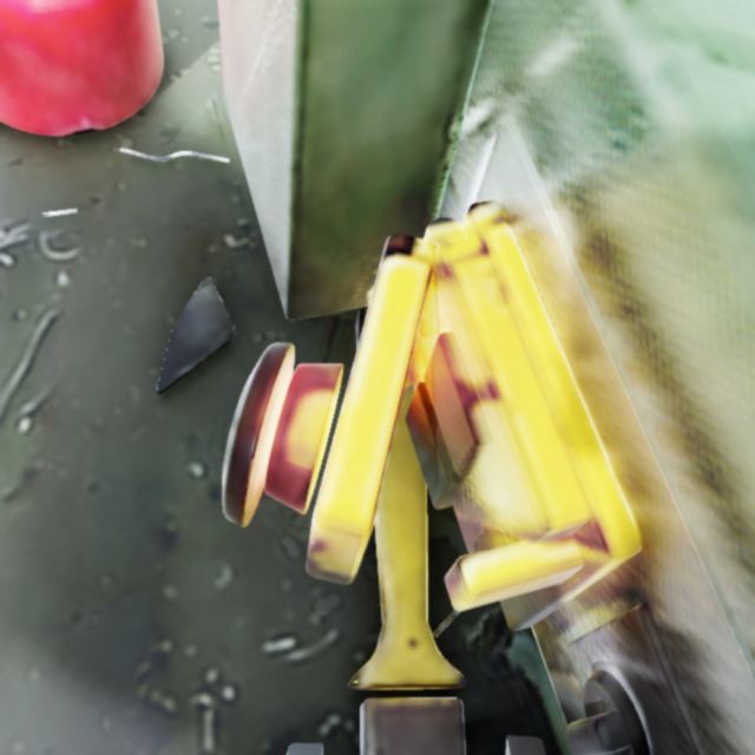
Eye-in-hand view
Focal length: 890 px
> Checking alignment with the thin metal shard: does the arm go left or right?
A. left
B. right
A.
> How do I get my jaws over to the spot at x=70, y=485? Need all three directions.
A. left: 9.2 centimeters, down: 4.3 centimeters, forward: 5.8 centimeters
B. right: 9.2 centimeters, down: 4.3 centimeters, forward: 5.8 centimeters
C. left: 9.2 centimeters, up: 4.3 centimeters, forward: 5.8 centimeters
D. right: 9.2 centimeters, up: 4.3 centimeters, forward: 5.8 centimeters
C.
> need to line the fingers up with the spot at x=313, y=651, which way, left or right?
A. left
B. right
A.
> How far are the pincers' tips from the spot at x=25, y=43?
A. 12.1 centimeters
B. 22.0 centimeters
B.
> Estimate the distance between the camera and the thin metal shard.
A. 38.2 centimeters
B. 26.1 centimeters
B.
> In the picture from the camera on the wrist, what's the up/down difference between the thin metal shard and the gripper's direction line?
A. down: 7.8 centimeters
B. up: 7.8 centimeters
B.
